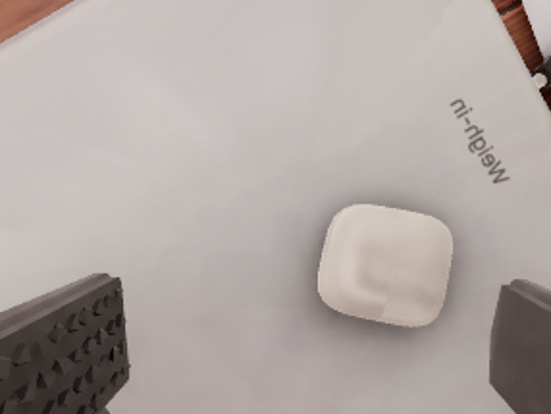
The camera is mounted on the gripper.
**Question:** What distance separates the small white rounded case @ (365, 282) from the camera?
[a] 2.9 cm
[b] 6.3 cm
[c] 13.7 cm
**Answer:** c

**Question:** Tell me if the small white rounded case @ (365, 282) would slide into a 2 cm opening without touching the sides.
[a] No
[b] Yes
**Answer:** a

